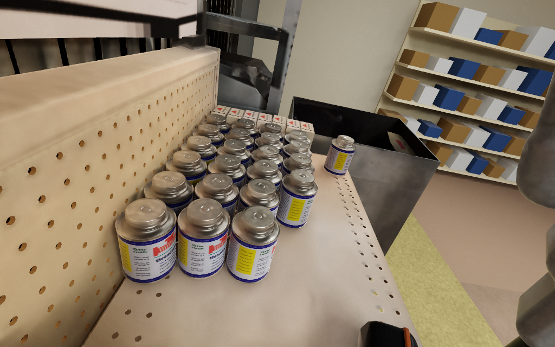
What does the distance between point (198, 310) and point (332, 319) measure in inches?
6.87

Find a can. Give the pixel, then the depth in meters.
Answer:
(334, 158), 0.663 meters

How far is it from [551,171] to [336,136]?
2.987 feet

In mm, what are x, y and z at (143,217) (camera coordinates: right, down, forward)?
(-153, 50, 288)

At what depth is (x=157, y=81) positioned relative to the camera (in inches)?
13.59

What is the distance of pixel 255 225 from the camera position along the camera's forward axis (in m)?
0.313

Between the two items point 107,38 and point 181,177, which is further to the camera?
point 107,38

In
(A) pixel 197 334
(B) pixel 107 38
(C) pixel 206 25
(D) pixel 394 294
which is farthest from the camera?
(C) pixel 206 25

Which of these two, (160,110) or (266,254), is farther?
(160,110)

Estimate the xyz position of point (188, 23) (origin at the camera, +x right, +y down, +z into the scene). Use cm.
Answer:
(-18.8, -31.8, 53.1)

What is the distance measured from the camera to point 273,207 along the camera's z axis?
0.385 m

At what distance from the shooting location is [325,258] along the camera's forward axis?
423 millimetres

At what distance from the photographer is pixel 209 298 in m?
0.324

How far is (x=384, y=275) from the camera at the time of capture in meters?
0.417

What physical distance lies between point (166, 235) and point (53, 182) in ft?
0.417

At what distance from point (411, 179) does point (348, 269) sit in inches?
23.93

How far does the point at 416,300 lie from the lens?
176.4cm

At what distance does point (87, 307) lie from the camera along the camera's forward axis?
27.8 cm
